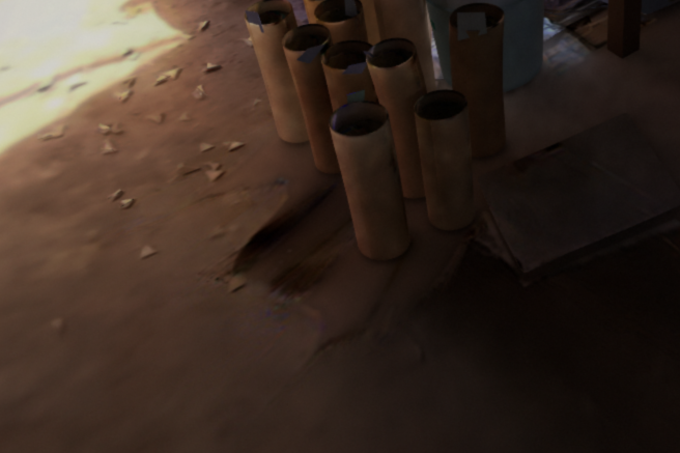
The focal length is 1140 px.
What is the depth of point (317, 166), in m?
3.05
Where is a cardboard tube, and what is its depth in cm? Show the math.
Position in the image: (446, 164)
Edges: (421, 163), (471, 156)
Span in the image = sqrt((471 - 421)^2 + (163 - 156)^2) = 50 px
Actual span ≈ 11.7 cm
Depth = focal length * actual span / span in the image = 1140 * 11.7 / 50 = 266.8 cm
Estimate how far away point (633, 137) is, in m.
2.84
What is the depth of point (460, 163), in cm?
264.4
